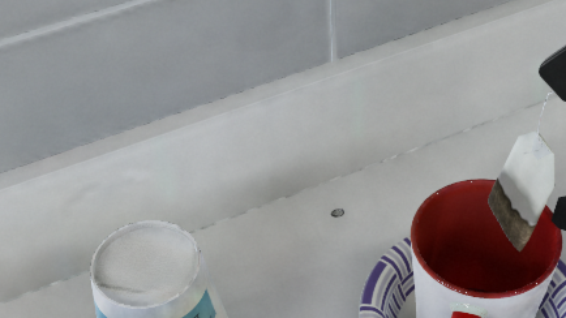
i need the depth for the spot at pixel x=258, y=179
Measure in centimetres.
=> 73.0cm
the tea bag at x=528, y=180 or the spot at pixel x=477, y=82 nearer to camera
=> the tea bag at x=528, y=180
Can you tell how far the spot at pixel x=282, y=274 is from the camera? Measure in centimetres.
=> 70.8cm
Farther one, the spot at pixel x=500, y=198 or the spot at pixel x=408, y=243?
=> the spot at pixel x=408, y=243
From where this photo was taken, how far away is the spot at pixel x=553, y=240? Measure in centimetres.
=> 58.1cm
Are the camera and the spot at pixel x=219, y=80 separated by more than 86cm?
=> no
need distance the spot at pixel x=500, y=198 to the tea bag at x=528, y=180
Measure in centimetres.
=> 2.5cm
